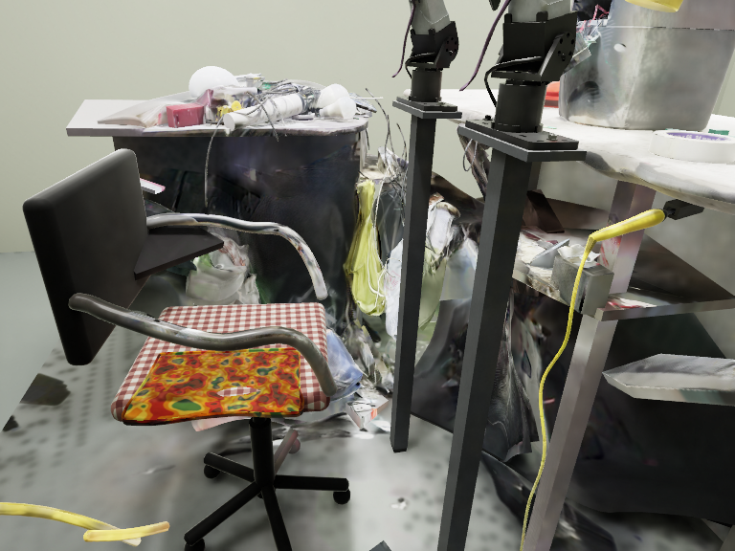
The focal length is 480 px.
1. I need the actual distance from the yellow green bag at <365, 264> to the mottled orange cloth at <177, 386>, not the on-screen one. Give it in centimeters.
Around 78.1 centimeters.
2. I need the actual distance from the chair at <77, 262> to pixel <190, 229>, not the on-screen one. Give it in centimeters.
Around 39.3 centimeters.
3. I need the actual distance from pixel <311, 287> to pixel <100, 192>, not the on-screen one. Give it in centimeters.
Around 84.0 centimeters.
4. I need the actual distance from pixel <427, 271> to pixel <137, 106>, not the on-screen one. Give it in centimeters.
Around 89.7 centimeters.
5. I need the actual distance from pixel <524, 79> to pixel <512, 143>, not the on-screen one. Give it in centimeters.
Around 8.5 centimeters.
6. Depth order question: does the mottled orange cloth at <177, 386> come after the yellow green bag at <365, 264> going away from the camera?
Nope.
